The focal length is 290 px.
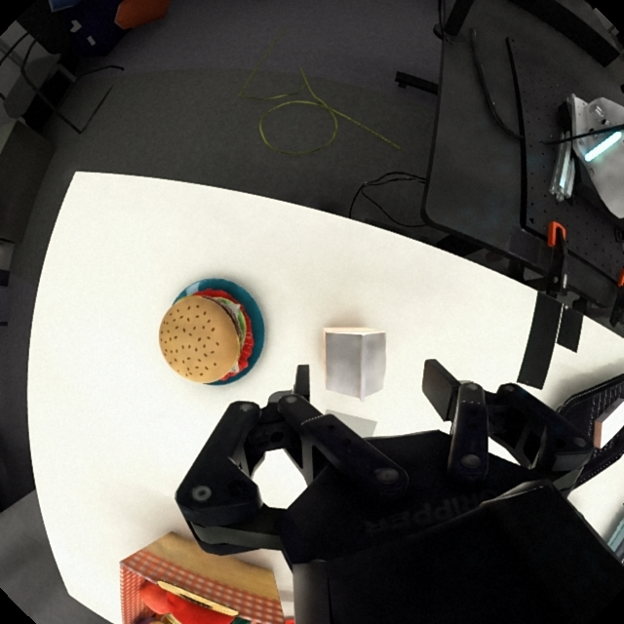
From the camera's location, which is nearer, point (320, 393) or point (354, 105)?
point (320, 393)

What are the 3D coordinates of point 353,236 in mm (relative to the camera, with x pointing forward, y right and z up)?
(259, 39, 70)

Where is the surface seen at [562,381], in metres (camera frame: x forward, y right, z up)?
(0.251, 0.308, -0.086)

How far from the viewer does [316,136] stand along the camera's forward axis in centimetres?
105.4

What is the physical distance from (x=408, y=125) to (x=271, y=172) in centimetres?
65.6

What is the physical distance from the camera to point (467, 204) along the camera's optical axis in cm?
29.9

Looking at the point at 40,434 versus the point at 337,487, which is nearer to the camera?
the point at 337,487

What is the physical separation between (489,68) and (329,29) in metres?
1.45

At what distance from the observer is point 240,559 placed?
0.825ft

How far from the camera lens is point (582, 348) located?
9.91 inches

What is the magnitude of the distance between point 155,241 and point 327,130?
1083mm

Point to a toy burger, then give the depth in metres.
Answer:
(208, 325), 0.193 metres

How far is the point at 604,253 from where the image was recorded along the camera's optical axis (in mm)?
280

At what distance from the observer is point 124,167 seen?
1066 millimetres

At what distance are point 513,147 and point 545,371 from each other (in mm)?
312

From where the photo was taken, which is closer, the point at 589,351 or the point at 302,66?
the point at 589,351

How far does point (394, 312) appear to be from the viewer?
0.842 ft

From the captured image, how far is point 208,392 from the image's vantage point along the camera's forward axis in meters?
0.26
